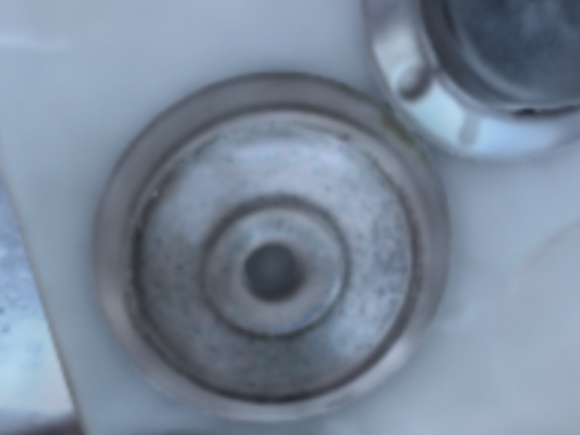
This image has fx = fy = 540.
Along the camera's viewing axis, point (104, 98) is 15.2 centimeters out.
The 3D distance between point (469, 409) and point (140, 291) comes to 12.0 centimeters.
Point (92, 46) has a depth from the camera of 15.0 centimeters.
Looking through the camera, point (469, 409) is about 19.2 centimeters away.
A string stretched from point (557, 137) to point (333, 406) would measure 10.1 centimeters.
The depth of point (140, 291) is 15.7 centimeters.
